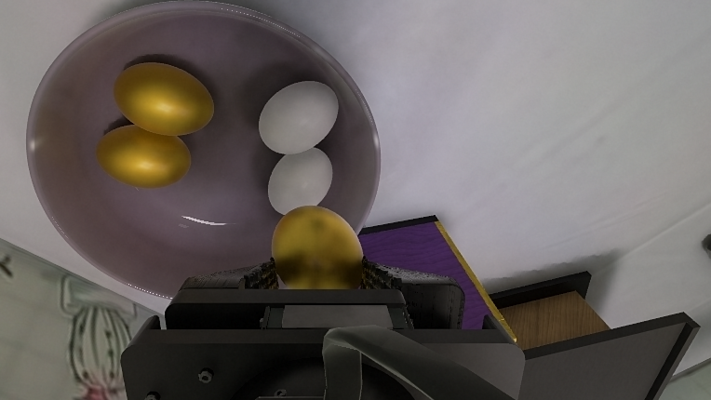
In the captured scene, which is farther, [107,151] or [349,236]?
[107,151]

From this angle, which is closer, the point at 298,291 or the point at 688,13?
the point at 298,291

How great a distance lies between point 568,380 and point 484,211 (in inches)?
7.14

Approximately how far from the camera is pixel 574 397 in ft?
1.378

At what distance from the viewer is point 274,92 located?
278 millimetres

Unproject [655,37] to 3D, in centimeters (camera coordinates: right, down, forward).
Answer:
(22.8, -12.5, 33.0)

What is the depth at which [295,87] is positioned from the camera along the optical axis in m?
0.252

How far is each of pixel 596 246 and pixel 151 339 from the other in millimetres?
479

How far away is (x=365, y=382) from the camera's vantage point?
92mm

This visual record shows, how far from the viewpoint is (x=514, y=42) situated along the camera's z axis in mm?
306

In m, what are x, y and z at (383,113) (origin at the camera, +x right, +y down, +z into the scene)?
(0.021, -0.068, 0.313)

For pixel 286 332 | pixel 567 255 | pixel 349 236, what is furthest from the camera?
pixel 567 255

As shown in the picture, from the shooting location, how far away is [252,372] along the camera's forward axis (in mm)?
96

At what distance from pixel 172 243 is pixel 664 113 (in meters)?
0.436

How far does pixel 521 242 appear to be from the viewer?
42.7 cm

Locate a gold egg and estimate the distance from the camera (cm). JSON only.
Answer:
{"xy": [181, 95], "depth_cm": 22.7}

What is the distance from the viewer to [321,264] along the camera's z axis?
17.4 centimetres

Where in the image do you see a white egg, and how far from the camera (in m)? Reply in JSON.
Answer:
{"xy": [304, 119], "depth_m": 0.248}

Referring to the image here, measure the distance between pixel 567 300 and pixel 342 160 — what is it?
33.3cm
